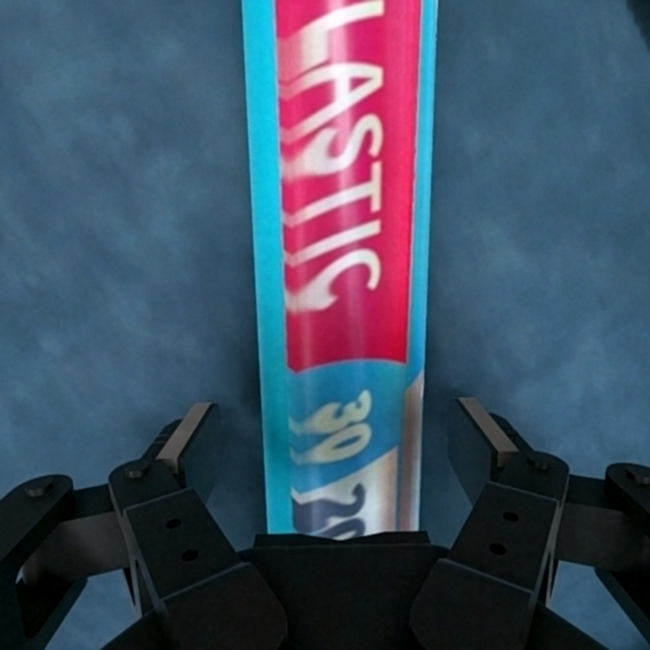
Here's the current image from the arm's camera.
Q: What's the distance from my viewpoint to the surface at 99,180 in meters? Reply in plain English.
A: Approximately 0.145 meters.
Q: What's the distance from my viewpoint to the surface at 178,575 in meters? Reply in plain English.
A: Approximately 0.067 meters.
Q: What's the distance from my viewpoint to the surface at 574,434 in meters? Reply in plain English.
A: Approximately 0.164 meters.
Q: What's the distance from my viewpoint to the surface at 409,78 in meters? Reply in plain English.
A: Approximately 0.100 meters.
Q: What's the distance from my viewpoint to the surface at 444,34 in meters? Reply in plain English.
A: Approximately 0.135 meters.
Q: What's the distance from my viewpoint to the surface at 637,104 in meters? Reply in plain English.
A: Approximately 0.139 meters.
